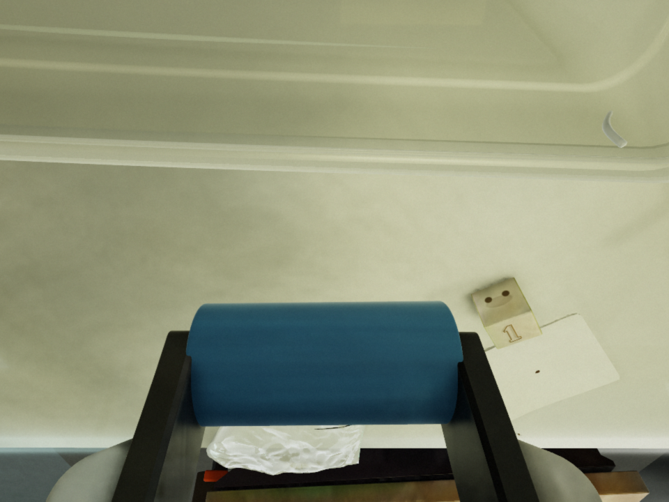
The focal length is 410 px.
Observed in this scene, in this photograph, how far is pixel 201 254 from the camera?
0.856 ft

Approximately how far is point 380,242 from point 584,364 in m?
0.228

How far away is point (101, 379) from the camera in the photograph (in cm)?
35.4

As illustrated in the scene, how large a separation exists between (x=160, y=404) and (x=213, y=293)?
21.4 cm

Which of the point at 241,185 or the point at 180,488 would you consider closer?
the point at 180,488

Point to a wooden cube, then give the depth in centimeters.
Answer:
(500, 309), 27.2 centimeters

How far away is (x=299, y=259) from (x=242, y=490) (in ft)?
1.607

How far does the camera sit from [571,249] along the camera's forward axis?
26.9cm

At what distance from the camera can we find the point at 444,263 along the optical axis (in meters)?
0.274

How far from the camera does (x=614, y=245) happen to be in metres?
0.268

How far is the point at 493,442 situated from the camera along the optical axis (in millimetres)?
75

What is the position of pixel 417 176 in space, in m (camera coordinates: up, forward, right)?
(0.041, 0.228, 0.045)

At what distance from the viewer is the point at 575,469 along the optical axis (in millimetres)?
76

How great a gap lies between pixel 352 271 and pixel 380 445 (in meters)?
0.272

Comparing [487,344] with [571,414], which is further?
[571,414]

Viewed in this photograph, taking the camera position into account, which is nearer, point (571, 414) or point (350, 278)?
point (350, 278)

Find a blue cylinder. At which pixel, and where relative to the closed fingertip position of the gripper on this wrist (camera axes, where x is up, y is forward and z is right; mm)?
(251, 381), offset (-5, -18, -15)

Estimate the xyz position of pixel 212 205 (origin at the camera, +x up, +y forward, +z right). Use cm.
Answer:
(2.6, 23.6, -7.1)

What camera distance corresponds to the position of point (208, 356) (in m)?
0.086
